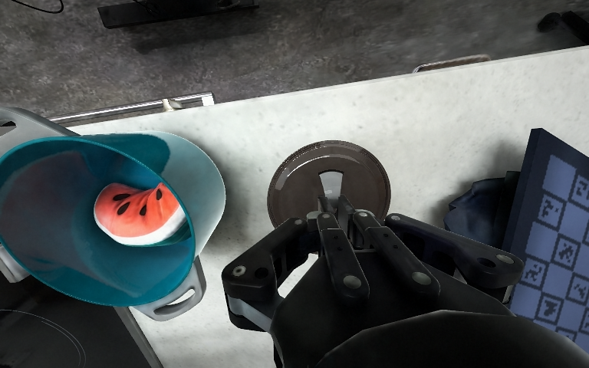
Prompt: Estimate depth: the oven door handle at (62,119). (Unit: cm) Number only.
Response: 43.8

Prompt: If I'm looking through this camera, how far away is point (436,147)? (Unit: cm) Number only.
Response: 18.6

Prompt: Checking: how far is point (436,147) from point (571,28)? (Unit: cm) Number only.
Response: 136.8

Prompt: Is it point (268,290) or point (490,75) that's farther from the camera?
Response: point (490,75)

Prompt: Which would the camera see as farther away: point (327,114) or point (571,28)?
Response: point (571,28)

